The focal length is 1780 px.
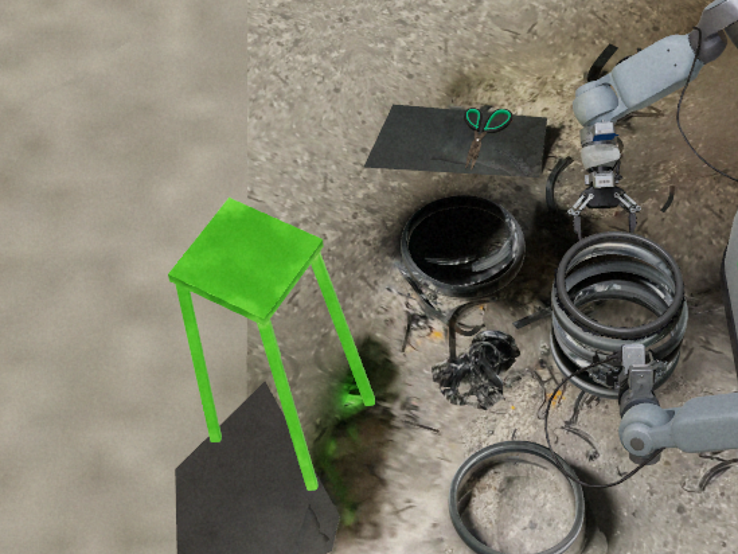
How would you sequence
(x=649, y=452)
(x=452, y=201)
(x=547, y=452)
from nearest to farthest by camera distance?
(x=649, y=452) → (x=547, y=452) → (x=452, y=201)

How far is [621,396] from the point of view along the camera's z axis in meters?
3.292

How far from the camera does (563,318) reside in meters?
3.494

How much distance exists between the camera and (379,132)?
13.154 ft

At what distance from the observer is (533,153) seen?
3961 millimetres

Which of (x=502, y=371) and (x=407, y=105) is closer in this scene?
(x=502, y=371)

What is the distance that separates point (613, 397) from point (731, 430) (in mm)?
514

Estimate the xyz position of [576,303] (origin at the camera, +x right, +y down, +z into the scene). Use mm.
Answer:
(429, 54, 3687)

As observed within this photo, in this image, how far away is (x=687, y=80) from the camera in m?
3.526

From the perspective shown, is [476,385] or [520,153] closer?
[476,385]

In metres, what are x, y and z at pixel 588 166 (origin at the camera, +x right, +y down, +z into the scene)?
(0.448, -0.227, 3.643)

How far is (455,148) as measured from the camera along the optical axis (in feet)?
13.043

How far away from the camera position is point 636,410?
3.181 m

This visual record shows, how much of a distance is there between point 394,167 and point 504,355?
552 mm

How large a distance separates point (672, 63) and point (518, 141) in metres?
0.525

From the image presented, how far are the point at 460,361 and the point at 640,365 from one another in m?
0.499

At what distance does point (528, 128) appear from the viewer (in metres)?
4.006
